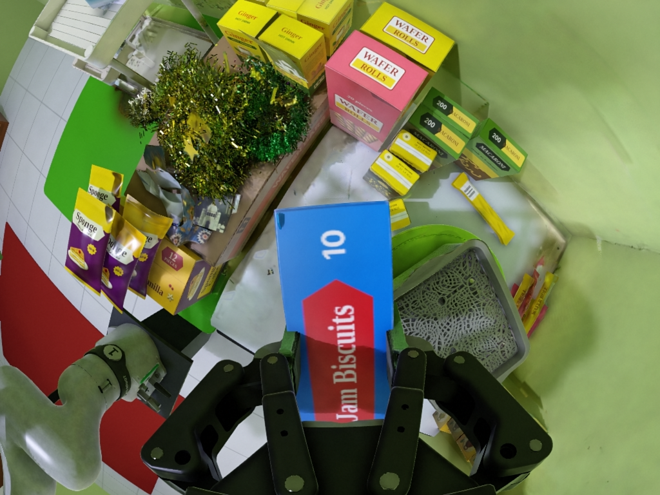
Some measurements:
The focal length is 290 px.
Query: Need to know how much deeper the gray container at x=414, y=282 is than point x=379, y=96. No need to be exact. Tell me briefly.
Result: The gap is 7 centimeters.
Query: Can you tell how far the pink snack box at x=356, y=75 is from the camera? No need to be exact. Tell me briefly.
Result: Approximately 28 centimeters.
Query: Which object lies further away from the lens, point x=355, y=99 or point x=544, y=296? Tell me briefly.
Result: Point x=544, y=296 is farther.
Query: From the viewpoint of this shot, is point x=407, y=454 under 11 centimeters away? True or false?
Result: True
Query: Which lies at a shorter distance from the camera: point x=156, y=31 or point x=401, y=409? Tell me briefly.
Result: Point x=401, y=409, I think.
